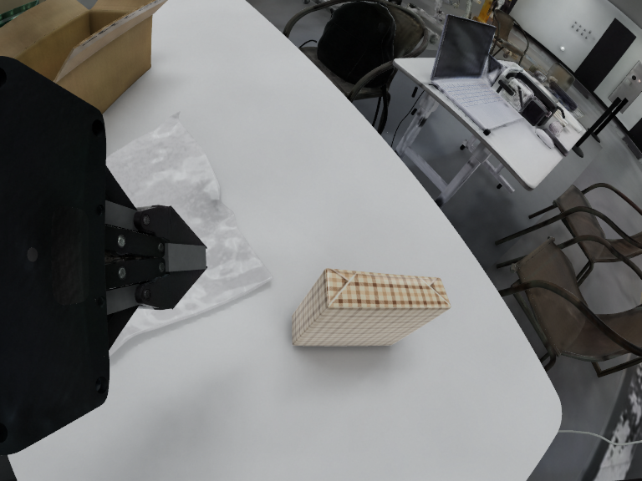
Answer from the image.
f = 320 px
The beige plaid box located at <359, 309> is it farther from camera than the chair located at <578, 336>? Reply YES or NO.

NO

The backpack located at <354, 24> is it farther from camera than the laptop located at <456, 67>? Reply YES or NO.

YES

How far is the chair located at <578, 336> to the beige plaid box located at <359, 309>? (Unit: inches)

48.6 in

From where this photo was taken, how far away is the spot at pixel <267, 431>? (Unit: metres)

0.243 m

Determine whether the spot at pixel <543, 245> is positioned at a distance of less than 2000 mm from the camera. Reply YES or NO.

YES

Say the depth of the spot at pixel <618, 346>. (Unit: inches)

28.1 in

